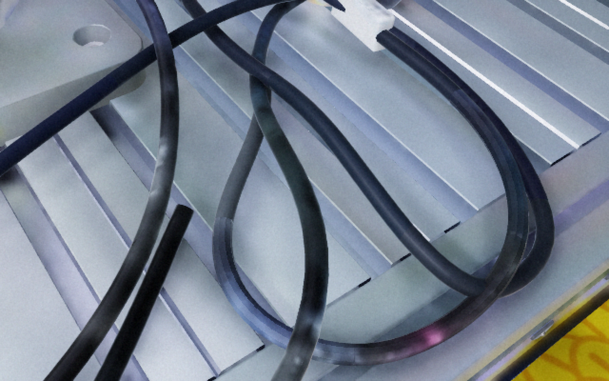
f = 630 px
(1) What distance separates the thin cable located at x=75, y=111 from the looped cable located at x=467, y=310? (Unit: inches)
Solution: 5.4 in.
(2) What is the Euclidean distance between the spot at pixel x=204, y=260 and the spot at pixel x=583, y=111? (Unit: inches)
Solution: 6.6 in.
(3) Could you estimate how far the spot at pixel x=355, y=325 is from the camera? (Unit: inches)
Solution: 7.3 in.
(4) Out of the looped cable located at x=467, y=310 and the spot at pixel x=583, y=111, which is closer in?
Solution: The looped cable located at x=467, y=310.
